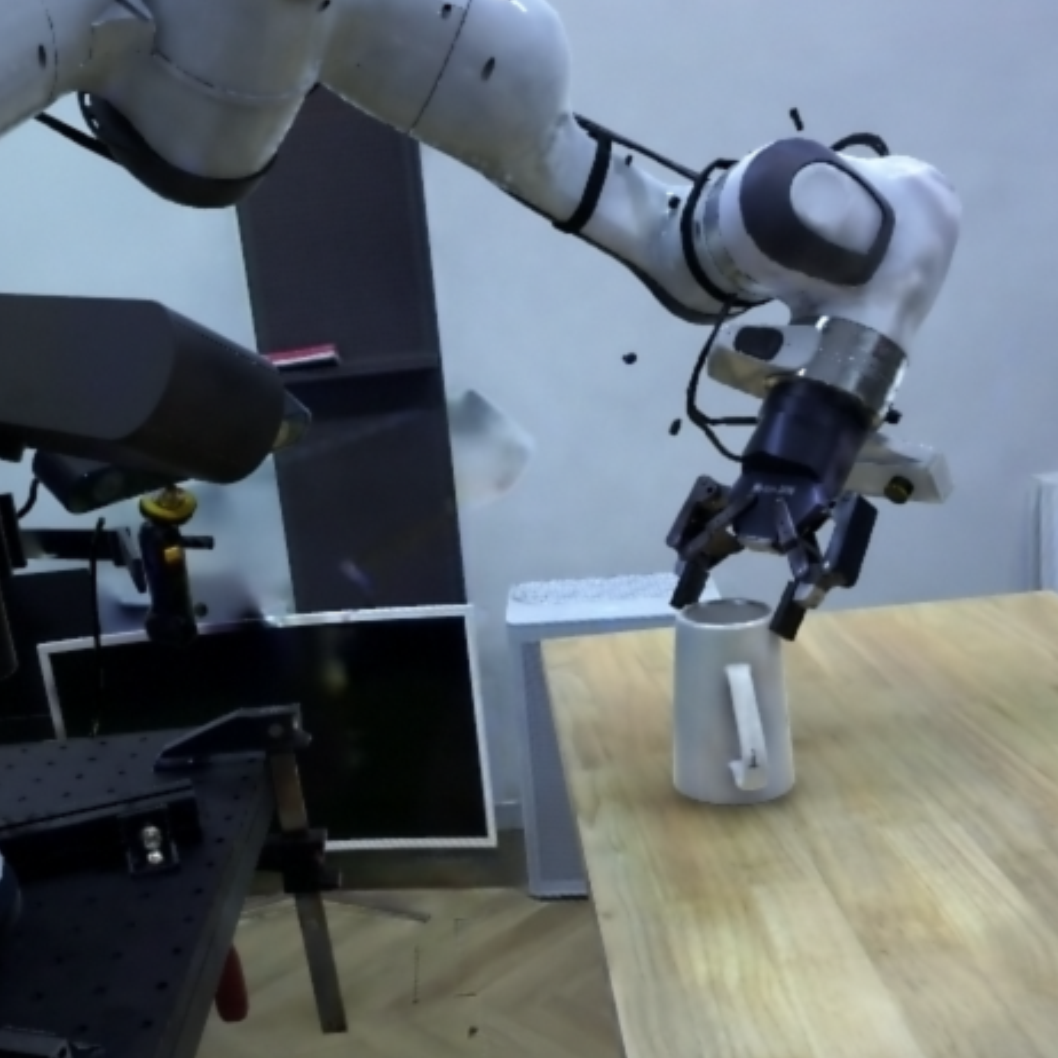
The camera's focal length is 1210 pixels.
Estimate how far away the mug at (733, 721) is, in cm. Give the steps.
Actual size ≈ 14.7 cm
Edge pixels: (733, 597), (733, 806)
Size in the image = 806 − 597 = 209 px
Distance from the camera = focal length × actual size / size in the image = 1210 × 14.7 / 209 = 85.1 cm
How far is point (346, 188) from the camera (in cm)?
200.1
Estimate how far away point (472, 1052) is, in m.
1.705
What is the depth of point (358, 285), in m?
2.047
